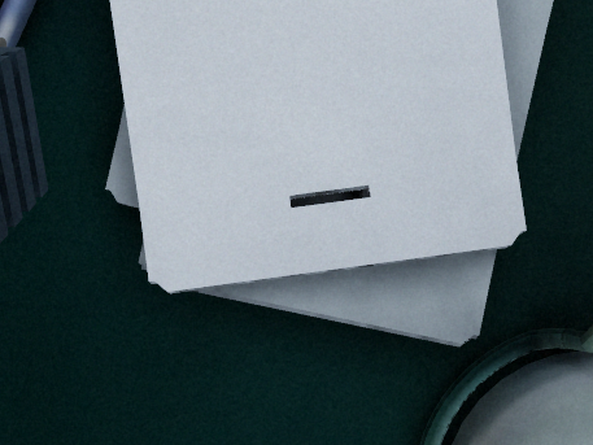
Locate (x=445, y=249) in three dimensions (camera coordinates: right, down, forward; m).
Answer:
(0.026, 0.005, 0.126)

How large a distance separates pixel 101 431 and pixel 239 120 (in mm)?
81

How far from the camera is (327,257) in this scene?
126mm

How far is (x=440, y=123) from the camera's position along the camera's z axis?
0.125 meters

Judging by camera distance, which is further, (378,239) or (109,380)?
(109,380)

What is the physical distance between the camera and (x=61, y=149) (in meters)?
0.160

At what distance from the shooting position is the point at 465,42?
12.5 cm

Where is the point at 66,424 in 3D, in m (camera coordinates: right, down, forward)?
(-0.051, 0.045, 0.163)

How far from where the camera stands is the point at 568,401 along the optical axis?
140mm

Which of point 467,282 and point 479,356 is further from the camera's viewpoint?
point 479,356

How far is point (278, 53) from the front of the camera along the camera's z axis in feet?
0.410

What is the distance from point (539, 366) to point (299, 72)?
0.083m

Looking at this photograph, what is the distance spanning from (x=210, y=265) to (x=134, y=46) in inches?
1.57

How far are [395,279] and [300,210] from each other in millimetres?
25

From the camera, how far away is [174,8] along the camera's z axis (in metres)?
0.125

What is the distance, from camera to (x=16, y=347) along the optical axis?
0.163 m

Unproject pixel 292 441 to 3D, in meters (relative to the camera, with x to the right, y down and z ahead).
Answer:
(-0.001, 0.049, 0.163)

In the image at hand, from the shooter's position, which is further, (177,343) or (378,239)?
(177,343)

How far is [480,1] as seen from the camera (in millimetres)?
124

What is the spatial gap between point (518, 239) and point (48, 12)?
0.114 metres

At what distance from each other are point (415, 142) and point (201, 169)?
0.037m
